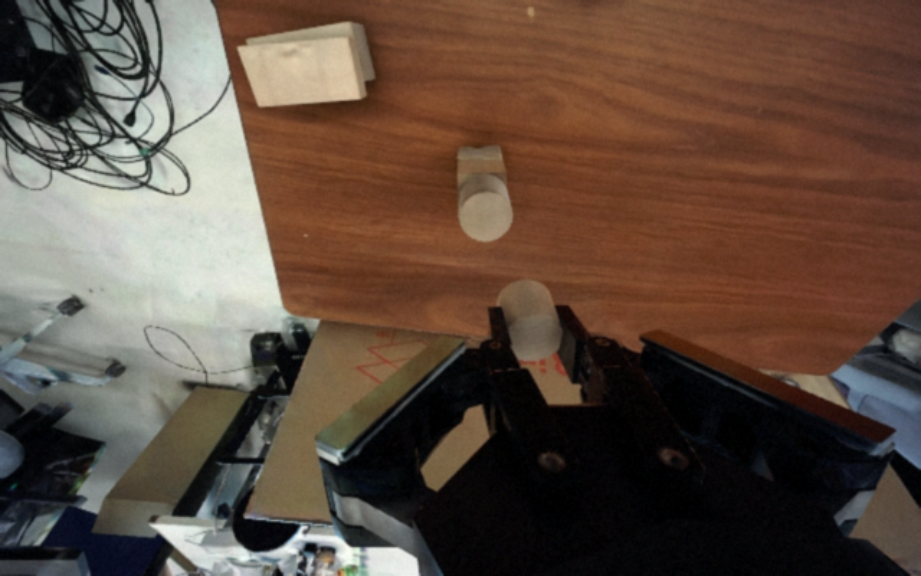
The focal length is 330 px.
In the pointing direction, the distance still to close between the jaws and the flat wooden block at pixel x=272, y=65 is 0.053m.
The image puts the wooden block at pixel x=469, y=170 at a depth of 0.199m.
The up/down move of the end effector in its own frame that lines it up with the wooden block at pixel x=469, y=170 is 0.073m up.
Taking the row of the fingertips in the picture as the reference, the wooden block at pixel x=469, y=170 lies above it.
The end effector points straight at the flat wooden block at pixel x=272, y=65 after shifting 0.136m to the left and 0.127m up.
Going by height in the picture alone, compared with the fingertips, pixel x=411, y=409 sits lower.
